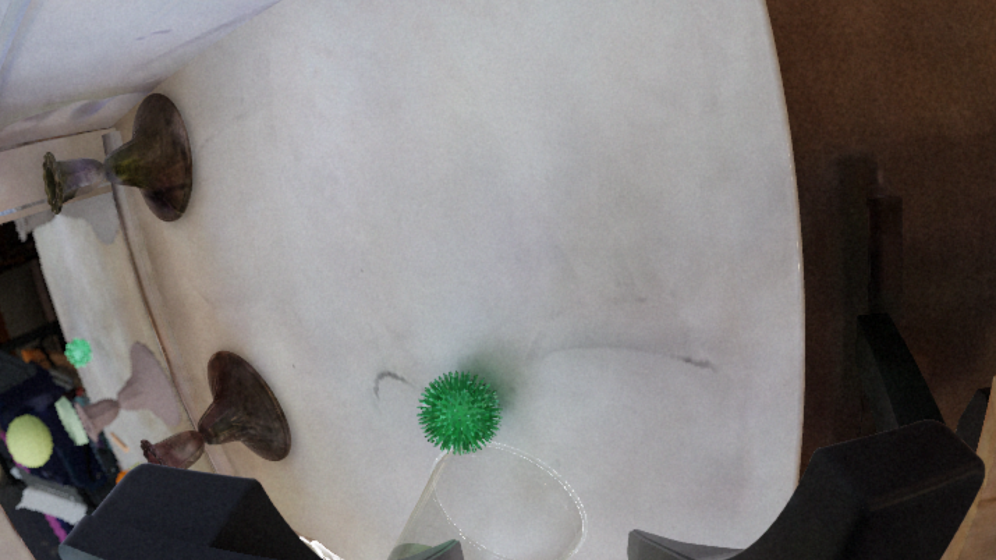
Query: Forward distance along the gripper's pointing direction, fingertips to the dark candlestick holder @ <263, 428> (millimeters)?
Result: ~159 mm.
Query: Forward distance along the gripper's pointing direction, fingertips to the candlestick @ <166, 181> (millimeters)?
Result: ~184 mm.
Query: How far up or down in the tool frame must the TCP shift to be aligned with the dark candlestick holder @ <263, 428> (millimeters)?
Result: 87 mm down.
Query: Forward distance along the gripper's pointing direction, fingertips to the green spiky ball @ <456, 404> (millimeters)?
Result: ~81 mm.
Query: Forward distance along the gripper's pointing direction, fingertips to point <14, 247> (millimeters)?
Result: ~127 mm.
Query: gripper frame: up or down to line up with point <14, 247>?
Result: Up.
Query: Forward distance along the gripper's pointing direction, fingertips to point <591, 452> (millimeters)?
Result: ~83 mm.
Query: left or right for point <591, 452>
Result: Right.
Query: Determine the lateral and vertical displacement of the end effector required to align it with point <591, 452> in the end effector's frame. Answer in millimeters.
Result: 26 mm right, then 30 mm down.
